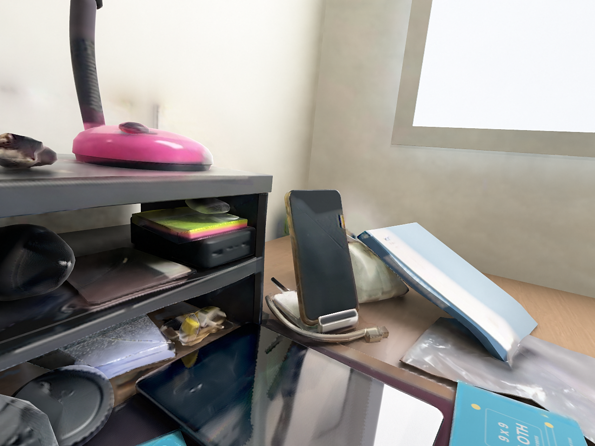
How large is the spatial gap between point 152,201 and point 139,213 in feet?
0.339

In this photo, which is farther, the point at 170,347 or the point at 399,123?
the point at 399,123

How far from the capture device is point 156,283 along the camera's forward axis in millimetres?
242

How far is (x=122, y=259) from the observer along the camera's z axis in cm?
28.5

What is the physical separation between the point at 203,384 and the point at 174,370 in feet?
0.103

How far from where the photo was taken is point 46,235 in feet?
0.669

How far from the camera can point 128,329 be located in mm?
295

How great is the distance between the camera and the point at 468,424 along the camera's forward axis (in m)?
0.250

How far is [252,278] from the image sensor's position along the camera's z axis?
0.349m

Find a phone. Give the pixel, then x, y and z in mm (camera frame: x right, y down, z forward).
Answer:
(321, 248), at (29, 30, 390)

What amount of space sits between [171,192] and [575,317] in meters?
0.585

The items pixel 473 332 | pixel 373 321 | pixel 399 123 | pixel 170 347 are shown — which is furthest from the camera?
pixel 399 123

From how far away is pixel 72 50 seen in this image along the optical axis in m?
0.252

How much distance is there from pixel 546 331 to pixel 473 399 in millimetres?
232

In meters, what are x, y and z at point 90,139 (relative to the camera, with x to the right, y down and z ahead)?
(-0.157, -0.064, 0.248)

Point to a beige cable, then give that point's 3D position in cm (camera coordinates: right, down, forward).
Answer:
(336, 339), at (4.1, 12.3, 34.5)

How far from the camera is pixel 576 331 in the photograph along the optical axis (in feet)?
1.435

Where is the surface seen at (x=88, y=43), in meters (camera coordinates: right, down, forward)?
(-0.163, -0.140, 0.253)

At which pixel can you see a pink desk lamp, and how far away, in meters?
(118, 146), 0.243 meters

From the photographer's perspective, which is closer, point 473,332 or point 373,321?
point 473,332
